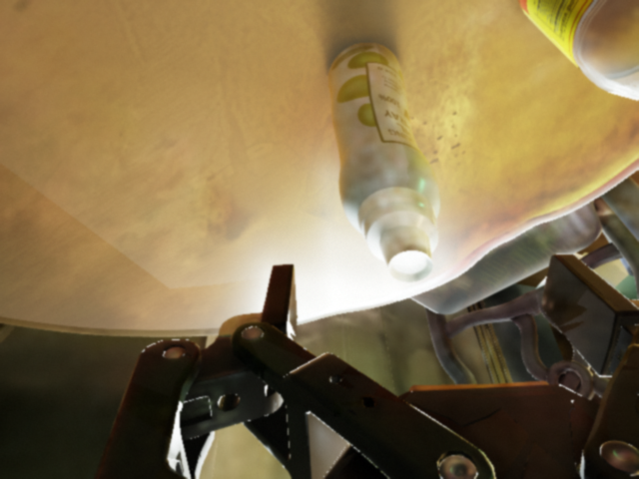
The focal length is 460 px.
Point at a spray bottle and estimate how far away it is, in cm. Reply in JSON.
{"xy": [365, 117], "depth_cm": 26.0}
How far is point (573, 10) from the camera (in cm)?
24.1
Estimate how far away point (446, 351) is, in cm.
99.6
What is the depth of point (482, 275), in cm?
91.9
